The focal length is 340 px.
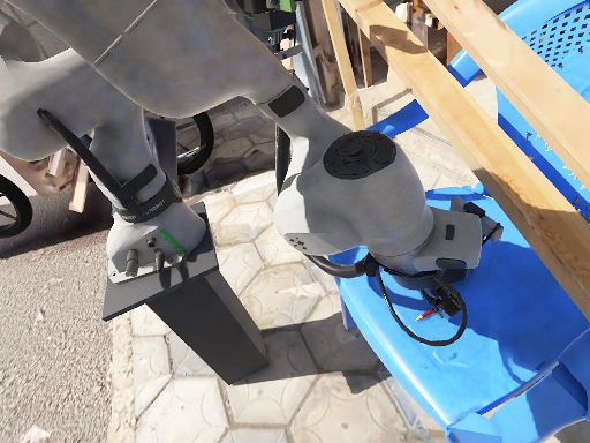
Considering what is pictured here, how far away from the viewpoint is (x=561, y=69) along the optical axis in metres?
0.548

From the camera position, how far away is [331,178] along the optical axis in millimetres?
323

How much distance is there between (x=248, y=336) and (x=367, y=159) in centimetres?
71.6

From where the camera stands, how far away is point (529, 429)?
371 mm

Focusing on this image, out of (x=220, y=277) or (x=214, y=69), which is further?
(x=220, y=277)

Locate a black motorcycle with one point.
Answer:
(165, 136)

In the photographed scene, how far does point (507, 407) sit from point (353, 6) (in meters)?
0.667

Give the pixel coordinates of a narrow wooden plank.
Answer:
(537, 211)

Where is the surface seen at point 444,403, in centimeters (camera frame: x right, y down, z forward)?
(20.6, 25.0, 46.3)

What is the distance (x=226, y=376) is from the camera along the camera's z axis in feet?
3.198

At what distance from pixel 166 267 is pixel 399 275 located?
0.471 meters

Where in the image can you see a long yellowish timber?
[355,104]

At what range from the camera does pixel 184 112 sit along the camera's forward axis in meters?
0.289

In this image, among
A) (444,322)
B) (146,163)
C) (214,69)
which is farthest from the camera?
(146,163)

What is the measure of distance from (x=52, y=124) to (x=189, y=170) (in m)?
1.582

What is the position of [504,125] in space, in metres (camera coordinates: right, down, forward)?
(0.403, -0.186, 0.648)

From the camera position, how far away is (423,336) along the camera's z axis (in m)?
0.538

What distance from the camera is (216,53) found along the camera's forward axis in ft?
0.864

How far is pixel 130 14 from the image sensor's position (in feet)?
0.737

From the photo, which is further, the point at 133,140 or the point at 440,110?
the point at 133,140
